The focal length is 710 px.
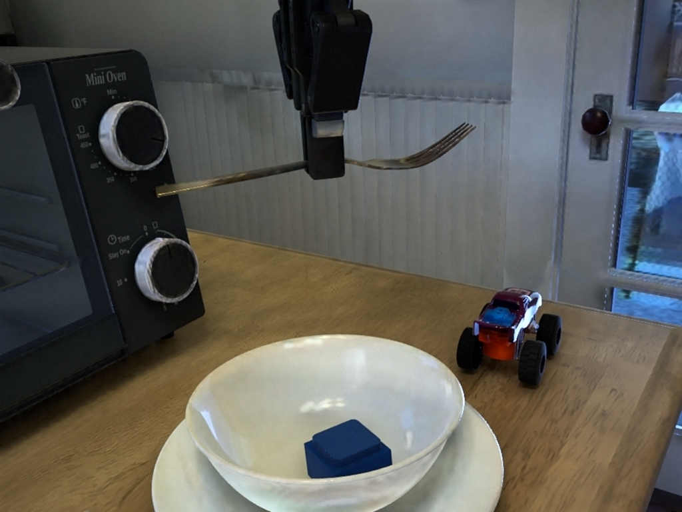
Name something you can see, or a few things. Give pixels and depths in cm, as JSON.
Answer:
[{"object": "metal fork", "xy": [419, 159], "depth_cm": 45.9}, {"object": "toy monster truck", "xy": [505, 310], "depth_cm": 44.0}]

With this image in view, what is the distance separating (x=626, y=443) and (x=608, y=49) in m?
1.19

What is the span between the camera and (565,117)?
1.49 metres

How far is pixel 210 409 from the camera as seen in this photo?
0.37 metres

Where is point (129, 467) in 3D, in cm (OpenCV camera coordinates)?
(-11.5, 11.5, 38.8)

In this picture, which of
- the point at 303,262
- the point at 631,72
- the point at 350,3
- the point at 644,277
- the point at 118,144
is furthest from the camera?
the point at 644,277

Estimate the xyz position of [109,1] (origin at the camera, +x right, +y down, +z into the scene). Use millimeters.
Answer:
(-686, -753, 2113)

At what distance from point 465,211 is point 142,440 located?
1355 millimetres

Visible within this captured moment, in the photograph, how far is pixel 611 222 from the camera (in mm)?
1511

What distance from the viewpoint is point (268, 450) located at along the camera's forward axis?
1.262 feet

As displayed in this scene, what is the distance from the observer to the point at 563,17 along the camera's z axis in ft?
4.62

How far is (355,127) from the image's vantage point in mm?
1773

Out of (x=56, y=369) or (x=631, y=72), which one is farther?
(x=631, y=72)

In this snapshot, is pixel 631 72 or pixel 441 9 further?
pixel 441 9

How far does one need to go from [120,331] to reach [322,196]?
1.47 metres

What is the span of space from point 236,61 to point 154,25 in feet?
1.03

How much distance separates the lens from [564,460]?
0.38 meters

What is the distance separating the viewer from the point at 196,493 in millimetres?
342
